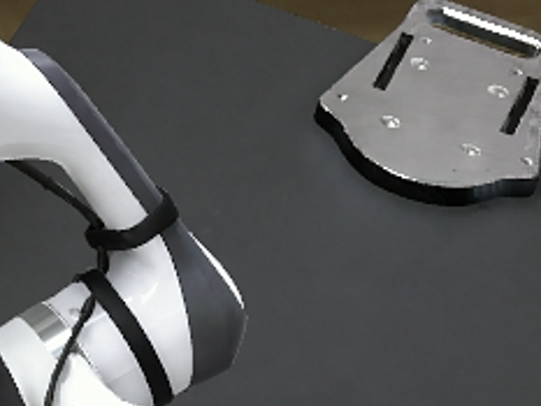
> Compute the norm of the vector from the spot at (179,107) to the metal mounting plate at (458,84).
0.8 feet.
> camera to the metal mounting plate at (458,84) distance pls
14.8 feet.
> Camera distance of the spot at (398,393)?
13.7 feet.
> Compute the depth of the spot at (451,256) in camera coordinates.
14.2 feet.
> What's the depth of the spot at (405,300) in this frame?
14.0 feet.
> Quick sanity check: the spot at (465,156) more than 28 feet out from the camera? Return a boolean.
False
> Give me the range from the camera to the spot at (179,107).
14.5 feet.
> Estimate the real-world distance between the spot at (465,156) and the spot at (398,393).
1.1 feet.
